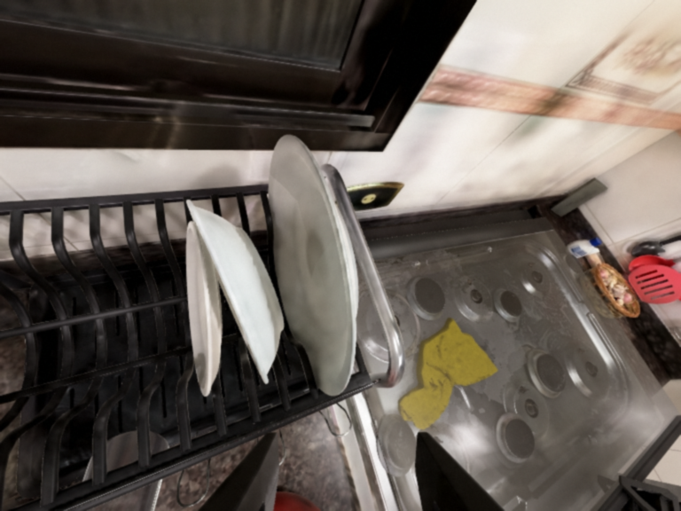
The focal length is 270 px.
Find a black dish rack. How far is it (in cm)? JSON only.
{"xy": [290, 404], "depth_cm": 25.4}
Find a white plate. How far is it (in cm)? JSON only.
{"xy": [309, 268], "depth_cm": 30.7}
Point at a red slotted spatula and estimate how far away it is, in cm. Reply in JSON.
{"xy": [664, 271], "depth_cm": 75.0}
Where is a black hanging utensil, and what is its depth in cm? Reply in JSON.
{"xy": [642, 248], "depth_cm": 79.9}
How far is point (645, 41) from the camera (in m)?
0.367
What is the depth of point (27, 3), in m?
0.189
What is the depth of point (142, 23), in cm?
21.8
